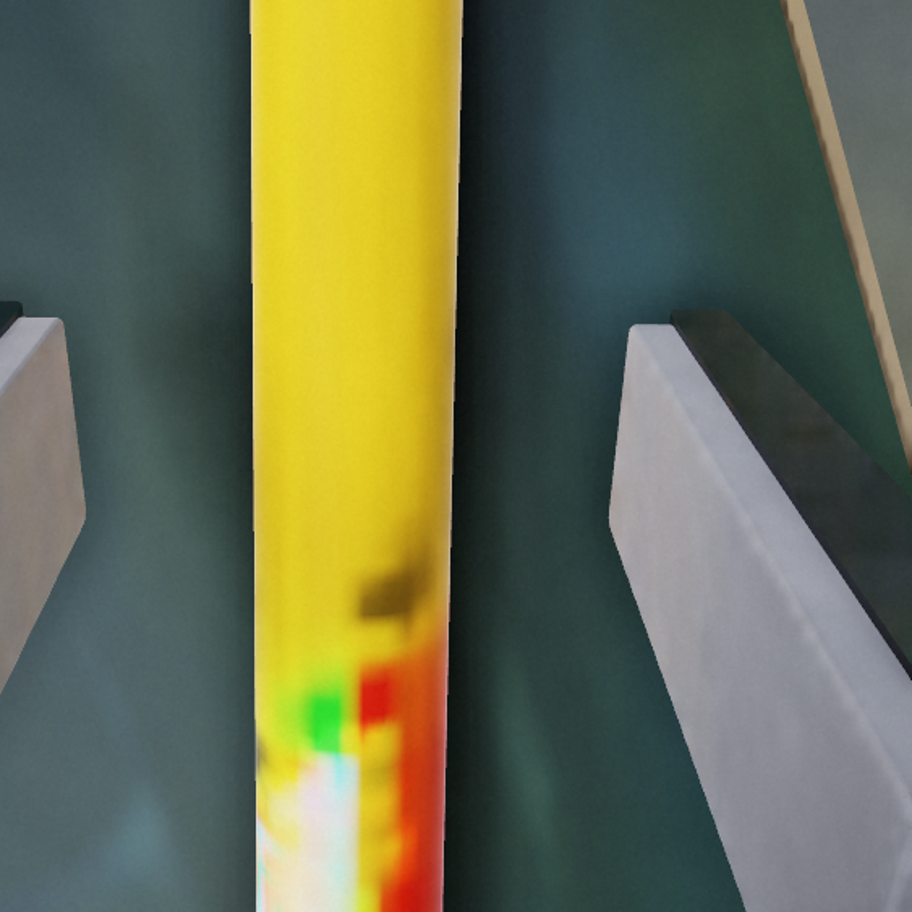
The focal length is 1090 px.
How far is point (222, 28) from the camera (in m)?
0.097
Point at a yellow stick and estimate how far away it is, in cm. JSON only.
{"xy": [331, 548], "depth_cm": 8.6}
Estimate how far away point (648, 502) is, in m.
0.074
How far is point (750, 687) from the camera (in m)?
0.054
